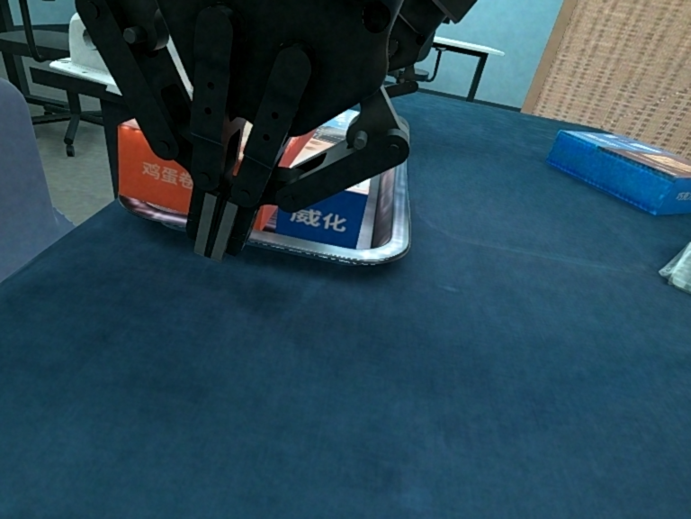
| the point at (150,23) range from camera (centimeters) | 14 |
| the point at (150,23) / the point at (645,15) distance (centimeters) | 121 |
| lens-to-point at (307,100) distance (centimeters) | 14 |
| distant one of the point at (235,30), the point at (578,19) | point at (578,19) |
